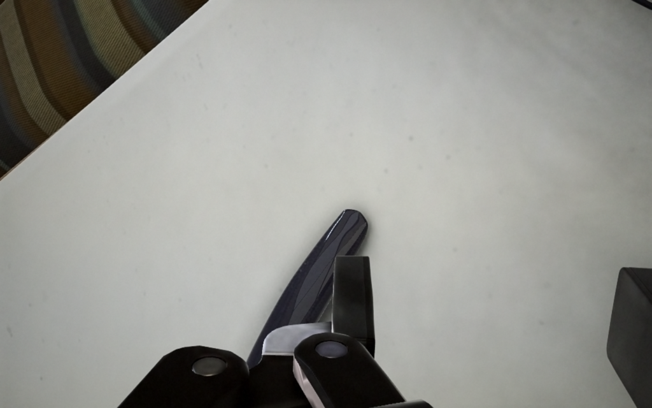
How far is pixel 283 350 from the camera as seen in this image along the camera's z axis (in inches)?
5.17

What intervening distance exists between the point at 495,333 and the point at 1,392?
267mm

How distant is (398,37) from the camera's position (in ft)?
0.959

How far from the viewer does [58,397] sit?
0.379 m

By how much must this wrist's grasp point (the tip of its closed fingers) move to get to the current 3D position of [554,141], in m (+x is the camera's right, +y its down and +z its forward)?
(0.041, -0.041, 0.089)

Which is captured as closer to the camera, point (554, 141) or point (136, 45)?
point (554, 141)

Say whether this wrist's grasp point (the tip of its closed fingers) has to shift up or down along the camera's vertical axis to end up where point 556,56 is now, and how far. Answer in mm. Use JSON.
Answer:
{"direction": "up", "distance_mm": 69}

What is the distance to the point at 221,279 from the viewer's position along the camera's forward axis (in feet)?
1.084

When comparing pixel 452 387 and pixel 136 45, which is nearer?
pixel 452 387

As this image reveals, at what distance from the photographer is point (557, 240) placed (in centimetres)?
25.7

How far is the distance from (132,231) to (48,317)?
7.0 centimetres

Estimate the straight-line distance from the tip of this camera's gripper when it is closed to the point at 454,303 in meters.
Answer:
0.106

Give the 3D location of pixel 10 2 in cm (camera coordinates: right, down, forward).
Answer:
(-20.1, -12.8, 49.7)

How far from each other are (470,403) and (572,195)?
7.9 centimetres

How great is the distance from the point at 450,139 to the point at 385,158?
27 mm

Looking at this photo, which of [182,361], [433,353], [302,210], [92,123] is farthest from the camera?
[92,123]

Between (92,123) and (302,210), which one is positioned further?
(92,123)

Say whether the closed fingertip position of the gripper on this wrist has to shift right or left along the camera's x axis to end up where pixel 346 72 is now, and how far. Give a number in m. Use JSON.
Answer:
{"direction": "left", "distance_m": 0.027}

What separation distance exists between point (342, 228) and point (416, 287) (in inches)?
1.39

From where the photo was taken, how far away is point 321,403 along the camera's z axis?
109mm

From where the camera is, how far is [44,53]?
0.475 m

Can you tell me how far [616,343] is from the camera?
0.163 m

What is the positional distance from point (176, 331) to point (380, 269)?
0.104 metres

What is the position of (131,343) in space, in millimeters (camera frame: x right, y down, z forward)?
(-88, 63, 356)

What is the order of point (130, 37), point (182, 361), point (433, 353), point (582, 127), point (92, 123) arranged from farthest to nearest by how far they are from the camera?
point (130, 37)
point (92, 123)
point (433, 353)
point (582, 127)
point (182, 361)

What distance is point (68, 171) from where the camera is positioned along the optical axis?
38.4 cm

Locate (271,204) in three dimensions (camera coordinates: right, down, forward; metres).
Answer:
(-0.022, 0.000, 0.319)
